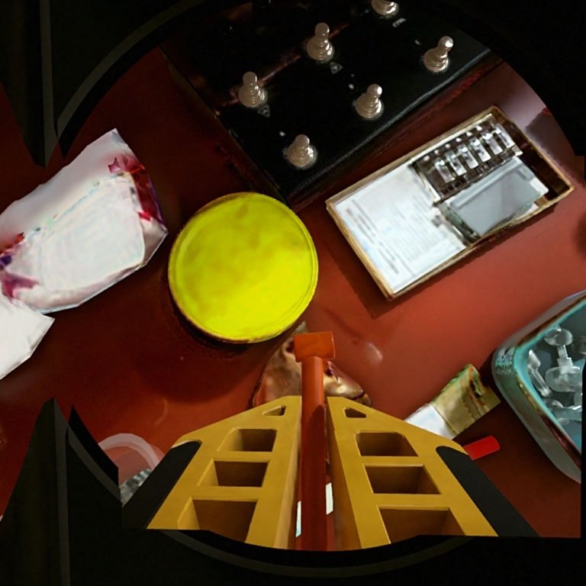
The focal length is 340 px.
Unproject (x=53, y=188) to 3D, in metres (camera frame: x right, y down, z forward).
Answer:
(-0.162, -0.070, 0.227)

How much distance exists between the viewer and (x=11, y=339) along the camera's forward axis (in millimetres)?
229

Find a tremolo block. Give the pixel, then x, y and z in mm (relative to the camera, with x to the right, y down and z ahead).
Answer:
(497, 186), at (145, -75, 239)

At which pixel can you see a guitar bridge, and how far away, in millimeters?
[445,163], 247 millimeters

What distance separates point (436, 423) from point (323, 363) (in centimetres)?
7.9

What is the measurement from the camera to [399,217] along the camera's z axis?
246 millimetres

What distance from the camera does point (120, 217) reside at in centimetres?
22.2

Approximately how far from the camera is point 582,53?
1.3cm

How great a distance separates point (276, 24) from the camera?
24.5cm

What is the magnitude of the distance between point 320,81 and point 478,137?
12.4cm

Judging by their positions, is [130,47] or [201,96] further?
[201,96]

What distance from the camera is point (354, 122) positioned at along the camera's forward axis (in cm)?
24.1

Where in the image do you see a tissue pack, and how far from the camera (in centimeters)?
[59,233], 21.9 centimeters

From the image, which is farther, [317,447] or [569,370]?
[569,370]

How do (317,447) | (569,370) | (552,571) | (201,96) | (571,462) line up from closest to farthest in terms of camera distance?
(552,571) → (317,447) → (571,462) → (569,370) → (201,96)

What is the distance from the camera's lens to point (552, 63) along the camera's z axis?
0.041ft

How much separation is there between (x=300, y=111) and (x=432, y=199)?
11.5 cm

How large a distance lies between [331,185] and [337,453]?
0.22m

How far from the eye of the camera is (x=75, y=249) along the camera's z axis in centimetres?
22.3

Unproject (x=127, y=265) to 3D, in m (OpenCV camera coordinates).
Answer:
(-0.118, -0.019, 0.240)
